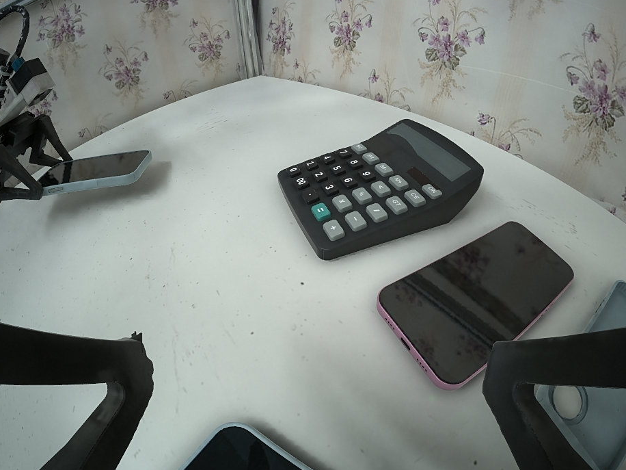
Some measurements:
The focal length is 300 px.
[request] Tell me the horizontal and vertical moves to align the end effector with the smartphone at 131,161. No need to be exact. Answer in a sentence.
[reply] It needs 8 inches to the left and 5 inches up.
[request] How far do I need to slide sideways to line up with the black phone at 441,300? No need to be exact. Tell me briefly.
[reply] Best guess: 3 inches to the right.
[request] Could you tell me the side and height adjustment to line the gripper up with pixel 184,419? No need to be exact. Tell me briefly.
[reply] Just 3 inches to the left and 2 inches down.
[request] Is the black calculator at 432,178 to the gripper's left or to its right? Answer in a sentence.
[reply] That's right.
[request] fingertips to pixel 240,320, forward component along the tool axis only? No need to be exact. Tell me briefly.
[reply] About 4 inches.
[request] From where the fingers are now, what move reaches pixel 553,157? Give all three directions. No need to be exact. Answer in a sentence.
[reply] 12 inches to the right, 5 inches up and 9 inches forward to get there.
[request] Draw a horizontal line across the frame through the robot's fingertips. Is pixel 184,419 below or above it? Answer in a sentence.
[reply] Pixel 184,419 appears below the robot's fingertips in the frame.
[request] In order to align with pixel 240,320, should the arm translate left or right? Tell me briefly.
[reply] Left for pixel 240,320.
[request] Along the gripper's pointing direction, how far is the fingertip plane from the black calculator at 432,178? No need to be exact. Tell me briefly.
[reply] Looks like 6 inches.
